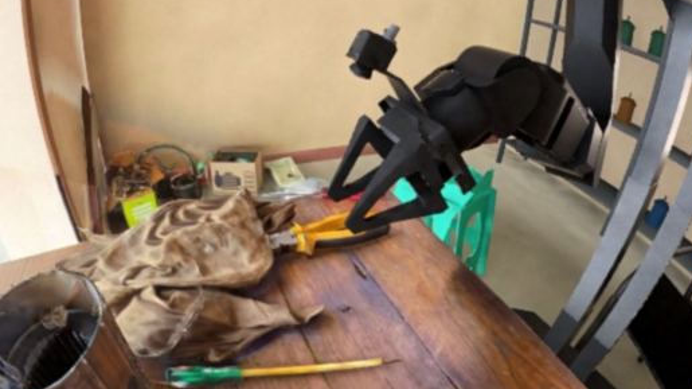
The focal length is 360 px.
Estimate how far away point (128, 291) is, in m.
0.336
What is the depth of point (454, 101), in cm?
26.3
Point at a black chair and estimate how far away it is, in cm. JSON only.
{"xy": [667, 325], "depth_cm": 80.5}
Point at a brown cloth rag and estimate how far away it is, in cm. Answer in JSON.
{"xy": [160, 264], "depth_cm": 36.6}
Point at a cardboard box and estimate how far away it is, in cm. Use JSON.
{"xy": [246, 162], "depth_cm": 206.2}
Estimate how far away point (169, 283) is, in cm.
34.4
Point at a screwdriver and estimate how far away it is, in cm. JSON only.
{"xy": [183, 378], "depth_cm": 29.2}
